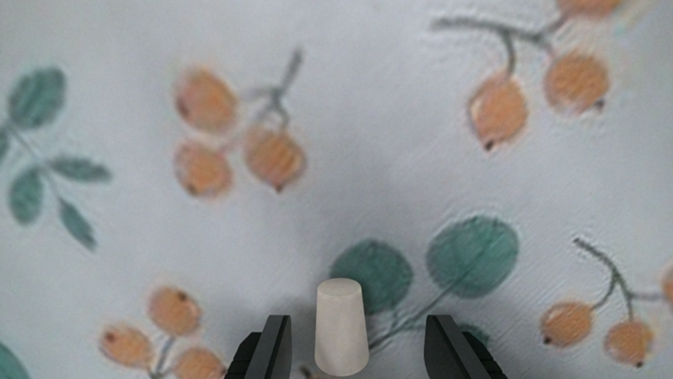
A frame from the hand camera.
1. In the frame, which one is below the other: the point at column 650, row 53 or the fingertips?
the fingertips
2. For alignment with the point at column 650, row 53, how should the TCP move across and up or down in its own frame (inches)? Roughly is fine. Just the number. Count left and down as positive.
-4, -4
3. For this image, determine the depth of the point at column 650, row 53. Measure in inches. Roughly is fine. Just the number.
3
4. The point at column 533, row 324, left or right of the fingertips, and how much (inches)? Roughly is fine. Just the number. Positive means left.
-3
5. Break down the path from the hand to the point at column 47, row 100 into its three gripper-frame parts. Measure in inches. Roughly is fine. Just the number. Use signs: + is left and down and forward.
4, -3, 1
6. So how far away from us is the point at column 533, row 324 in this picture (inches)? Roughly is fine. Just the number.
4
